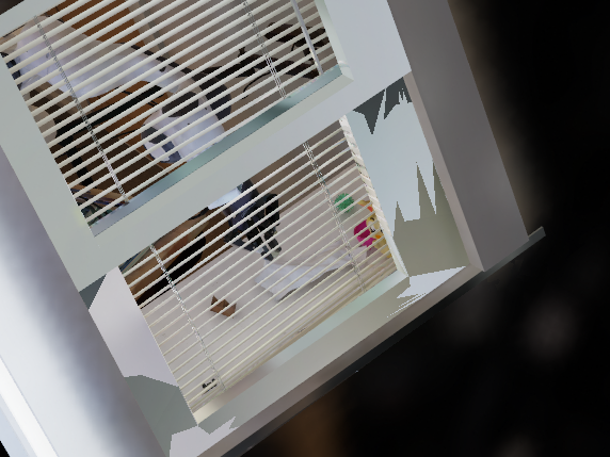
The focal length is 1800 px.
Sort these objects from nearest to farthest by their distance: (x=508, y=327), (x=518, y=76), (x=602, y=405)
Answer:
(x=518, y=76)
(x=508, y=327)
(x=602, y=405)

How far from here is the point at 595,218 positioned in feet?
10.38

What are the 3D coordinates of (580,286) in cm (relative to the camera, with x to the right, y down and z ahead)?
(49.0, 10.2, 320.2)

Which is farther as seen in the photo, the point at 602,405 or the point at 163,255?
the point at 163,255

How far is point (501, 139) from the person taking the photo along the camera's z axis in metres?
2.98

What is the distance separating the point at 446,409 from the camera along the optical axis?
313.1 centimetres

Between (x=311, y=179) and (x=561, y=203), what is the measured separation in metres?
1.73

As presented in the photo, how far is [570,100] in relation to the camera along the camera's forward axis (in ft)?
9.95

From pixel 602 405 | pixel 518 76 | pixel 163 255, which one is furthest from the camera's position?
pixel 163 255

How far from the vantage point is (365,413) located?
3032 mm

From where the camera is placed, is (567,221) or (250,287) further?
(250,287)

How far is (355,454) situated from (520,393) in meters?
0.35

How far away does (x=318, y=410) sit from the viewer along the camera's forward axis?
2.97 metres

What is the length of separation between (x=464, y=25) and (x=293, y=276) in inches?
26.20

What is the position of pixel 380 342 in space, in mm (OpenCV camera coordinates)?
(125, 190, 2997)

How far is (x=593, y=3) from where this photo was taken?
117.45 inches

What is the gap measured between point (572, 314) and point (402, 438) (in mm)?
390

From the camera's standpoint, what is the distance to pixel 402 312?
3.04m

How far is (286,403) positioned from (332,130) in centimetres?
158.7

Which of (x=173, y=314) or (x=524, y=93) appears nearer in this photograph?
(x=524, y=93)

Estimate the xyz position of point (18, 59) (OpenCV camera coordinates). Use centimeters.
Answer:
(-53.1, -31.5, 334.2)

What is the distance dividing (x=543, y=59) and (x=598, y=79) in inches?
5.36

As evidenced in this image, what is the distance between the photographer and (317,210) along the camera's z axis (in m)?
3.50
